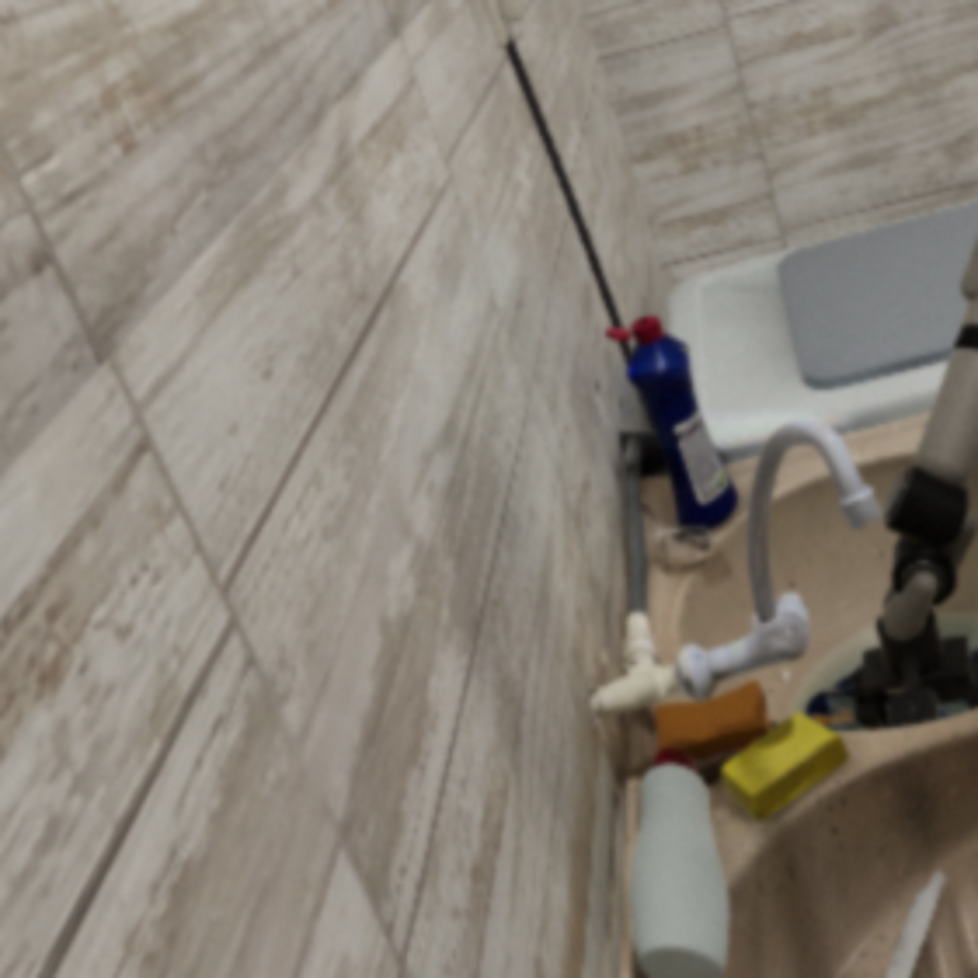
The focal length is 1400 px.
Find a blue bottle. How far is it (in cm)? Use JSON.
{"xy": [680, 443], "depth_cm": 148.0}
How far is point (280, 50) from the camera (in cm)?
80.5
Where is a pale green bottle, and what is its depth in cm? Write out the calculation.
Location: (659, 906)
Edges: (630, 868), (723, 868)
Span in the image = 723 - 630 = 93 px
Actual span ≈ 6.9 cm
Distance from the camera = focal length · actual span / span in the image = 1400 · 6.9 / 93 = 103.9 cm
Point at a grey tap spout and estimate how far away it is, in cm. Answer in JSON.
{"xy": [861, 509], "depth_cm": 92.4}
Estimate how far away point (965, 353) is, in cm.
128.4
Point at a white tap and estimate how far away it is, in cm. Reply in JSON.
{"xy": [694, 676], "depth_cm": 109.4}
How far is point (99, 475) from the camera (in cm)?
48.7
